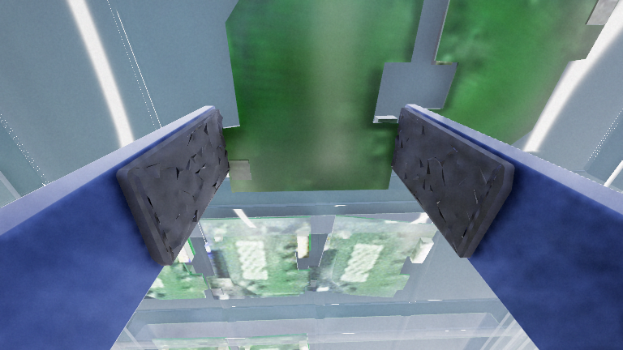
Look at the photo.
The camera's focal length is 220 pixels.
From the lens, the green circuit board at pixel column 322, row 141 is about 88 millimeters away.
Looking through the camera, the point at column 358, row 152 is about 91 millimeters away.
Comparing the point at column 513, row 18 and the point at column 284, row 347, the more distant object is the point at column 284, row 347.
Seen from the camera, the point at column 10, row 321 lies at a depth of 25 millimeters.
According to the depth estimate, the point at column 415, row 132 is 73 millimeters from the camera.
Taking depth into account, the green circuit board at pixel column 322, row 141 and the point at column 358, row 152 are 16 millimeters apart.
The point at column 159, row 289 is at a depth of 172 millimeters.
